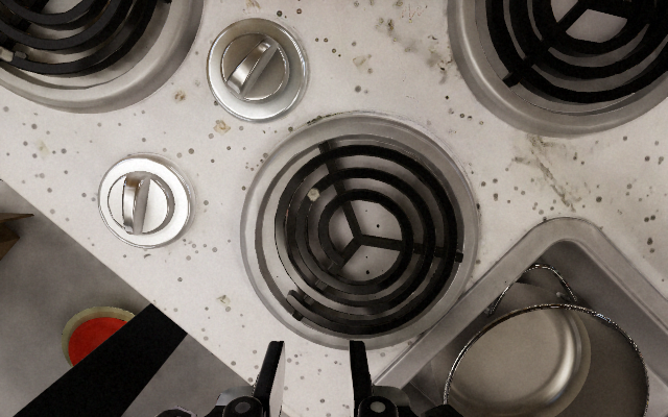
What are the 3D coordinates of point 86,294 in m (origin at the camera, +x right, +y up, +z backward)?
(-0.546, -0.190, -0.814)

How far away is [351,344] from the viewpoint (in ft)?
0.498

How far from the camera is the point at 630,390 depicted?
0.798 feet

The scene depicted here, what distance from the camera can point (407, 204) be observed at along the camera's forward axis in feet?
0.671

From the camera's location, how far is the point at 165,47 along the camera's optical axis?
0.187m

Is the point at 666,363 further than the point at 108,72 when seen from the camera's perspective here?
Yes

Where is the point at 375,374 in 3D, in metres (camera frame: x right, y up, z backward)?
(0.025, -0.102, -0.226)

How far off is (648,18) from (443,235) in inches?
5.67

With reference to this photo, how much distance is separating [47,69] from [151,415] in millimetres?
917

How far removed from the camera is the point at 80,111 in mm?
197

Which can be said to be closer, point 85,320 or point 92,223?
point 92,223

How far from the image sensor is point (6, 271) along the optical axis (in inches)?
31.76

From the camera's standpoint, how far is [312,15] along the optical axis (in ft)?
0.641

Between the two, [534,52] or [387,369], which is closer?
[534,52]

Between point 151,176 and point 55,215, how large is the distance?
67mm

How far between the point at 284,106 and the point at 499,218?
136 millimetres

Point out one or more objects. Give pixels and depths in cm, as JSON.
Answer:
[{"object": "stove knob", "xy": [243, 70], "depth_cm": 18.0}]

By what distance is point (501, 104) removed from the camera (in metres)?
0.193
